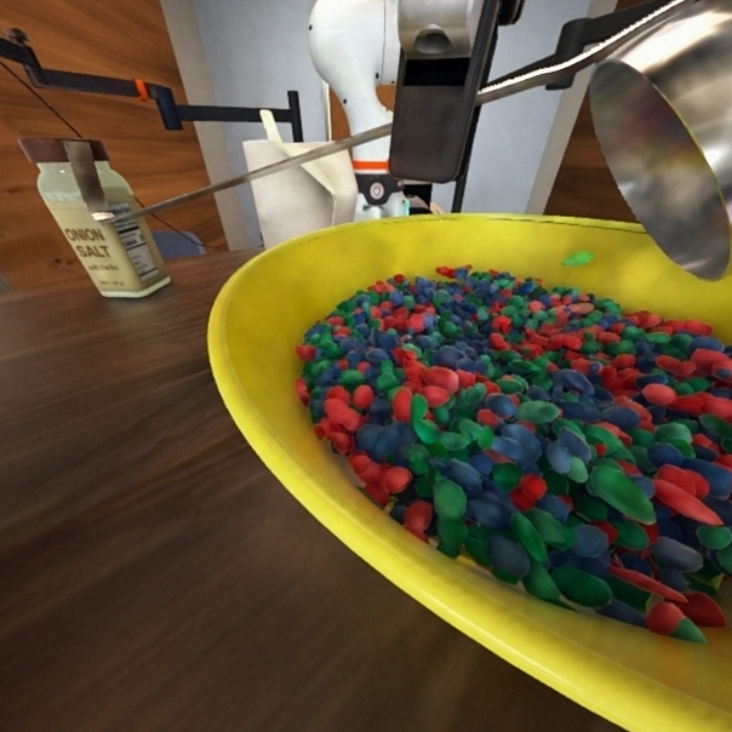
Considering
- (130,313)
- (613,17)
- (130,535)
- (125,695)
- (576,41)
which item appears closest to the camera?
(125,695)

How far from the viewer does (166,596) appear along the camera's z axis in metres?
0.07

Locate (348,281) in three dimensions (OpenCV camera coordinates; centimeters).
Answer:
(-0.9, -4.2, 13.3)

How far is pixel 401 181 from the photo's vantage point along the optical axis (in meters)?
0.59

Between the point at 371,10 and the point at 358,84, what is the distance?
0.288 feet

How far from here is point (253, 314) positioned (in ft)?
0.25

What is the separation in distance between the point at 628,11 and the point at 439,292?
29.16 inches

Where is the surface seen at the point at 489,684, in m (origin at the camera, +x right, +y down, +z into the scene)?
(0.027, 0.071, 0.064)

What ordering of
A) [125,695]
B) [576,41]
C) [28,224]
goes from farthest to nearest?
[28,224] > [576,41] > [125,695]

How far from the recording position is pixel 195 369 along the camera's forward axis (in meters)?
0.15

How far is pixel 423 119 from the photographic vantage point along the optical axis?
0.254ft

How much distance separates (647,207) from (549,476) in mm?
108

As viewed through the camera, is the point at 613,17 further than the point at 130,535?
Yes

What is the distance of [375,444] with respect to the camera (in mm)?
62

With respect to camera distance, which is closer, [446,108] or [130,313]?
[446,108]

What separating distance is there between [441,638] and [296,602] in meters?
0.04

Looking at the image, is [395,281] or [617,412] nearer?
[617,412]

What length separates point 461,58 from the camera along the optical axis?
72 millimetres

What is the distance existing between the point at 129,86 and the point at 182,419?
1.03 meters

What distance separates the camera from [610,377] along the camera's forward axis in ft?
0.31

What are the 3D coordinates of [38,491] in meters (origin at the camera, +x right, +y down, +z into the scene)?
(-0.119, 0.045, 0.096)

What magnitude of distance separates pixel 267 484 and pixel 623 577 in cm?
9.4

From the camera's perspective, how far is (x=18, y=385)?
0.14 meters
